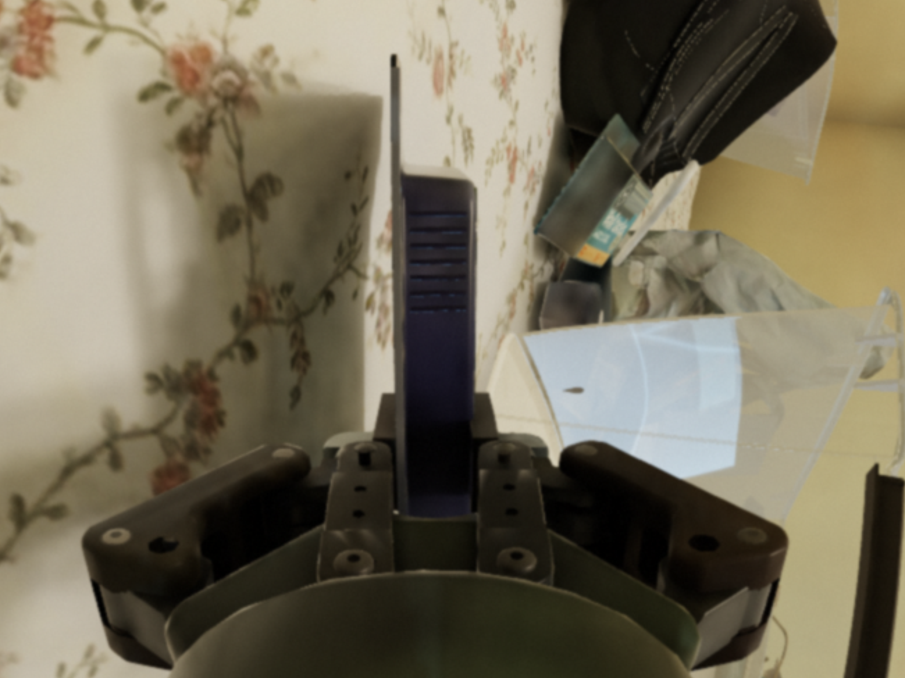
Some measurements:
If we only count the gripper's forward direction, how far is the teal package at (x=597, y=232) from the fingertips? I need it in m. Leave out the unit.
0.308
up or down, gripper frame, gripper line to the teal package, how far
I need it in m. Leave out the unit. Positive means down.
-0.021
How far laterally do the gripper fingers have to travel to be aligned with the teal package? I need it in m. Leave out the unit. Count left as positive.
-0.118
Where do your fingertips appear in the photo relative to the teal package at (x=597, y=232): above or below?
below
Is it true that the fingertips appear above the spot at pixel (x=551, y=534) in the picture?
yes
